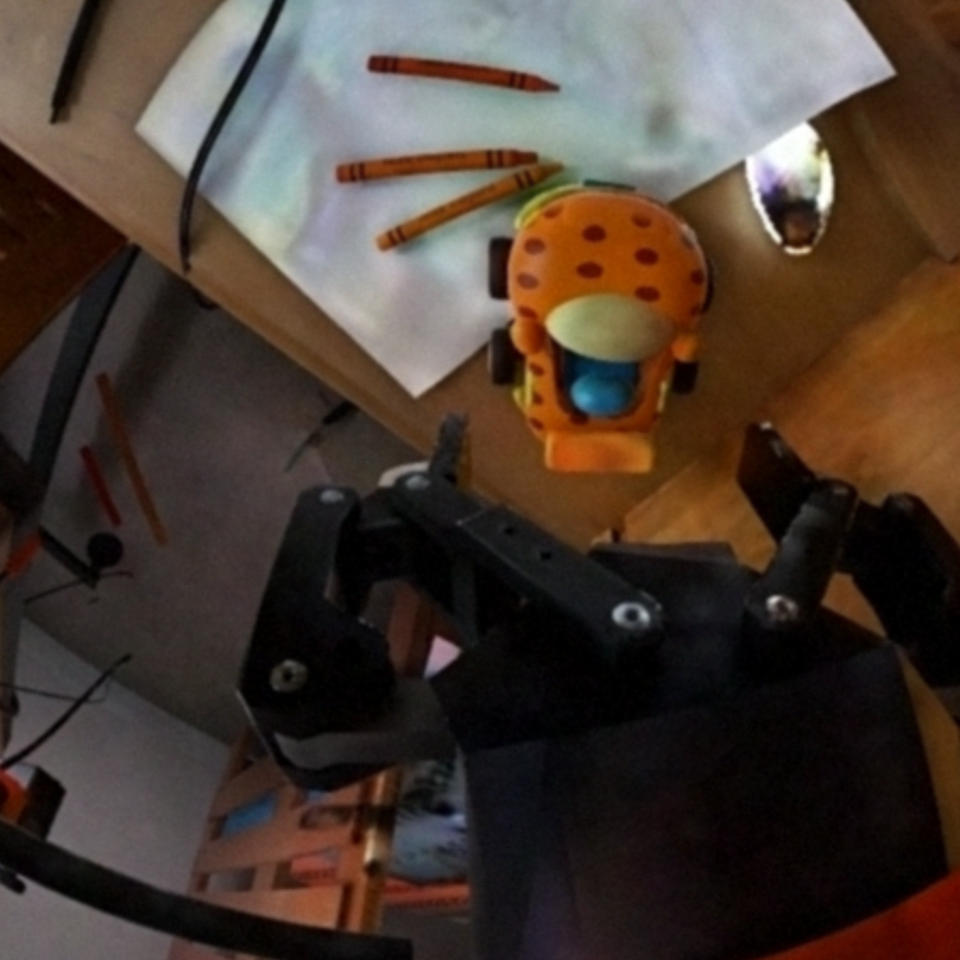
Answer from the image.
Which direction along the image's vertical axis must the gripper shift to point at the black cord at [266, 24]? Up
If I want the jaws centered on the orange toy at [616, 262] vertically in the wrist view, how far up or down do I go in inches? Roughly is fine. 2in up
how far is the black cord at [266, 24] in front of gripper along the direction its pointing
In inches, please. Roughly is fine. ~3in
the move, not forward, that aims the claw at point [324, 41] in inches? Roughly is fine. 4in left, then 6in up
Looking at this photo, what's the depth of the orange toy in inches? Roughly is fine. ~7in
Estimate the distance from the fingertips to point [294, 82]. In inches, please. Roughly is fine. ~8in
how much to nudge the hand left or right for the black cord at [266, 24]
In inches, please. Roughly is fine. 5in left
